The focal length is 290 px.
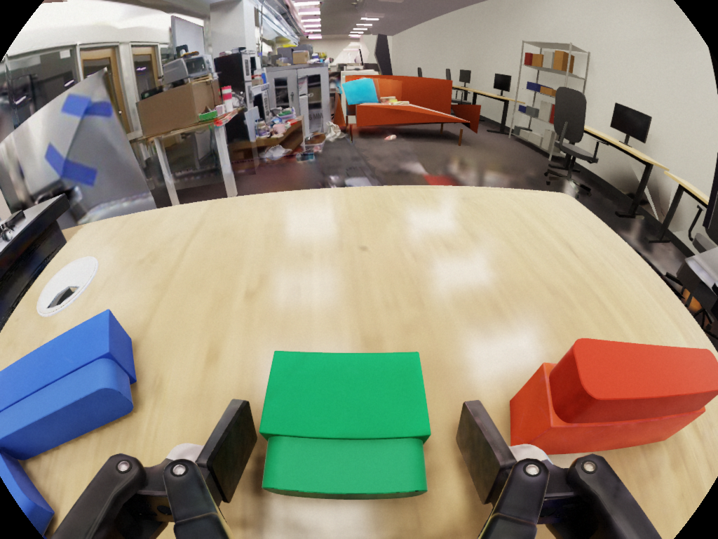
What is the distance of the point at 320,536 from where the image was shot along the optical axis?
79 mm

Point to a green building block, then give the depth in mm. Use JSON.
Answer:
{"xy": [367, 403], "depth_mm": 99}

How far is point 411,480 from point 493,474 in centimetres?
2.8

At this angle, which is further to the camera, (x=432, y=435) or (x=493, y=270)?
(x=493, y=270)

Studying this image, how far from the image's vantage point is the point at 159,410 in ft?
0.38

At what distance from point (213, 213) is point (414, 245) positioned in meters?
0.21

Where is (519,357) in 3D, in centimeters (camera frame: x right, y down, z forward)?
(9.6, 5.3, 14.7)

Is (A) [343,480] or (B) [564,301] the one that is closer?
(A) [343,480]

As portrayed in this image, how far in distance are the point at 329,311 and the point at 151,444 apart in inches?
5.28

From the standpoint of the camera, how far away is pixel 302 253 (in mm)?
225

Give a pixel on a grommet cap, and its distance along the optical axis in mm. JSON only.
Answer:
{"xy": [78, 274], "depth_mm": 196}

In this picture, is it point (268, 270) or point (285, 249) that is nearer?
point (268, 270)

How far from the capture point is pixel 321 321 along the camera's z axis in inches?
6.73

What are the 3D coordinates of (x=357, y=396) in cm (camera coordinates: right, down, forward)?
(-0.1, 4.8, 10.1)

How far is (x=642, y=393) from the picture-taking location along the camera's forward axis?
0.203ft

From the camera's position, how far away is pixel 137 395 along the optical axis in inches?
4.70

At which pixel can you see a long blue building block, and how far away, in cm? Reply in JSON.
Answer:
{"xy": [54, 377], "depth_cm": 8.5}

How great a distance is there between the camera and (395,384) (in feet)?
0.34

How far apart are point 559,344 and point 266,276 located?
8.27 inches

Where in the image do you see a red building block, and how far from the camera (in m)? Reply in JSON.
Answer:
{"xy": [573, 412], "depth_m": 0.074}

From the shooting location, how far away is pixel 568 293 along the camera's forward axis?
18.8cm
